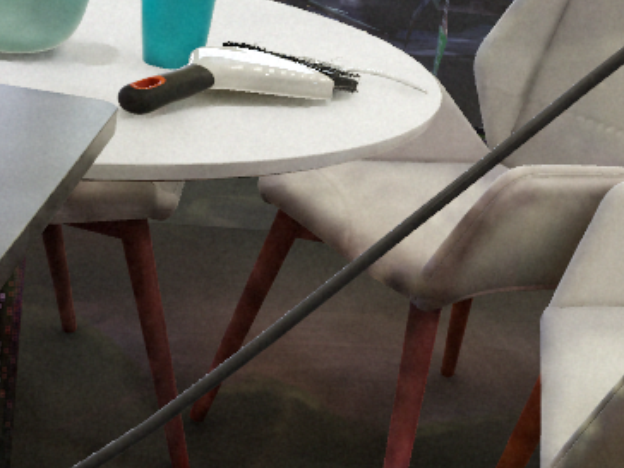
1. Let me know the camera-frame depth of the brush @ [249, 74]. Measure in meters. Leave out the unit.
1.36
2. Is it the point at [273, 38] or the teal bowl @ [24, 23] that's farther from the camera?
point at [273, 38]
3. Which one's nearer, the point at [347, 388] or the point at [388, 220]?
point at [388, 220]
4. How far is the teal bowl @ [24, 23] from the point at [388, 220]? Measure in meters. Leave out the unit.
0.75
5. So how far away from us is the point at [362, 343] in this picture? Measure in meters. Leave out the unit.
2.75
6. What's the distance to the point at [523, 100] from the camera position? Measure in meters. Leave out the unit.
2.38
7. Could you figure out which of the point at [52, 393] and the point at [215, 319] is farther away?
point at [215, 319]
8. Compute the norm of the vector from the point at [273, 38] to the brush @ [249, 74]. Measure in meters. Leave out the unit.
0.33
